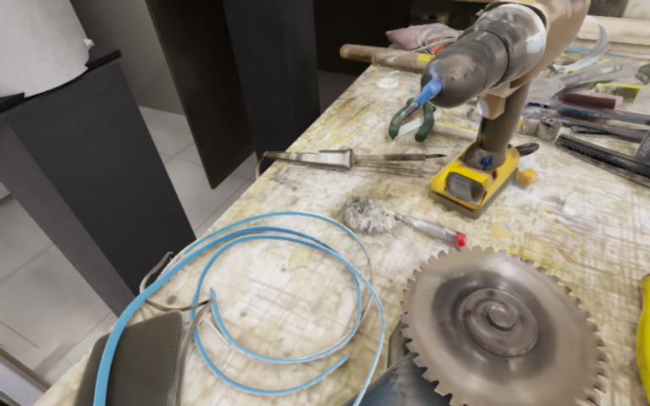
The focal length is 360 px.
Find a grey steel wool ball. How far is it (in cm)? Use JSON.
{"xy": [369, 212], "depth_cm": 37.6}
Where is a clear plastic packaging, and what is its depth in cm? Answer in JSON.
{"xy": [619, 68], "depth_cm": 55.9}
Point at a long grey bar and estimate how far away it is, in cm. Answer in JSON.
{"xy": [634, 119], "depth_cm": 47.7}
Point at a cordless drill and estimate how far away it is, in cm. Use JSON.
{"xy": [502, 64], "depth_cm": 24.0}
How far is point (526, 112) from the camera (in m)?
0.547
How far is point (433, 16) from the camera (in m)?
0.856
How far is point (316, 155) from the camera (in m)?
0.464
